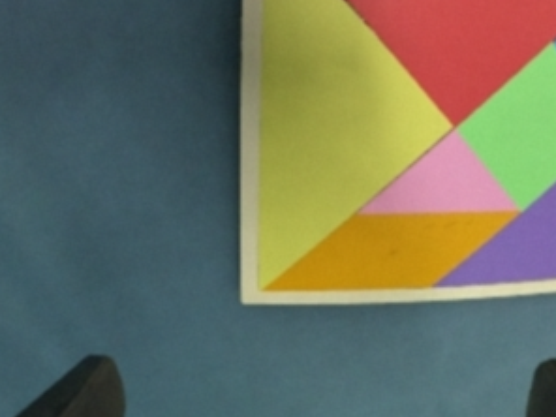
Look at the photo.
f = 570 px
Guess how far the spot at (40, 188) is from the lens. Give it in centimeters. No need to be exact. Answer: 18 cm
how far away is the spot at (179, 235) from the camera in this shot
Give it in centimeters. No need to be exact. Answer: 19 cm
How far off is the spot at (301, 124) from whoever took this picture? Give it in centimeters. No need to be exact. Answer: 17 cm
Of the spot at (365, 414) and the spot at (245, 239), which lies nearer to the camera? Answer: the spot at (245, 239)
What's the camera's distance to the spot at (145, 275)? Give it in centimeters. No need to be exact. Answer: 20 cm
From this vantage point, how far off is the spot at (526, 241)? Give it in centimeters. No need to be exact. Answer: 19 cm
